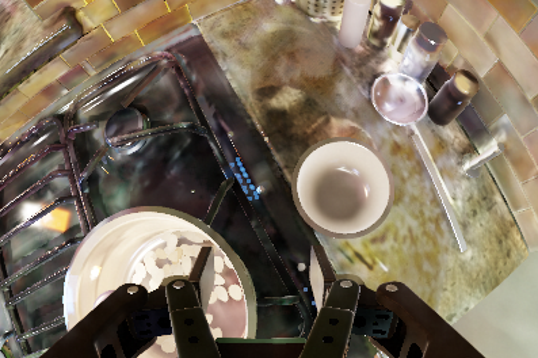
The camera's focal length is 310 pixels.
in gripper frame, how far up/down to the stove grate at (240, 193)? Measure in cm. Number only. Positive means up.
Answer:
-2.6
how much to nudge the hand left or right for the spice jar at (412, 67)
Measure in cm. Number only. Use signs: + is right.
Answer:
22.0
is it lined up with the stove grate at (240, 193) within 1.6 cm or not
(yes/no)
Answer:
No
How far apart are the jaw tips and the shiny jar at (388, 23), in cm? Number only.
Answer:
42.4
